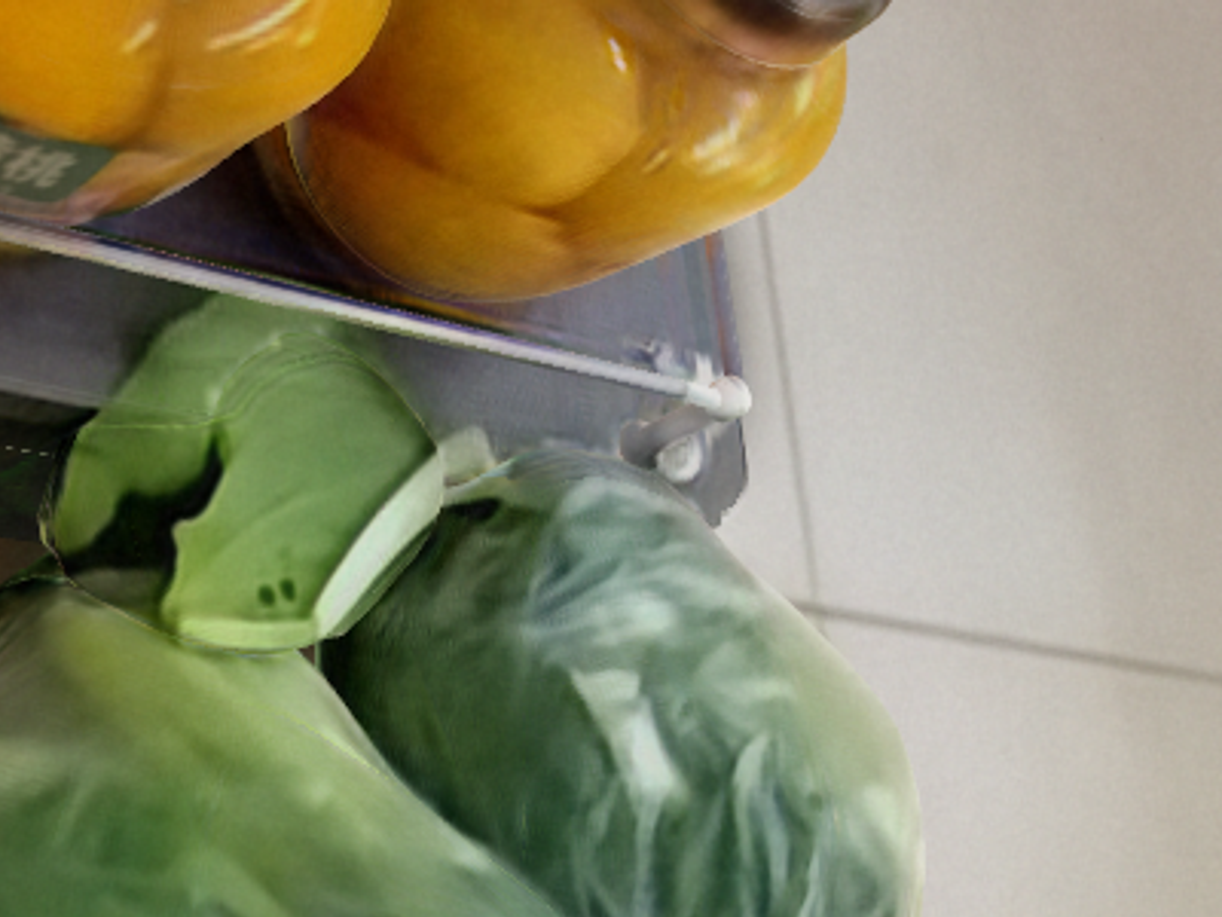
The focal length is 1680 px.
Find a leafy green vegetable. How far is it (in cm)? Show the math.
Pixel: (233, 533)
Opposite edges: (73, 434), (427, 540)
Apparent size = sqrt((427 - 73)**2 + (540 - 434)**2) = 370 px
Real size ~ 9.4 cm
Distance = focal length * real size / apparent size = 1680 * 9.4 / 370 = 42.7 cm
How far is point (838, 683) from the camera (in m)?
0.480
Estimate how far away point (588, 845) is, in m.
0.416
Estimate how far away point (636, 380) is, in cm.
43.8
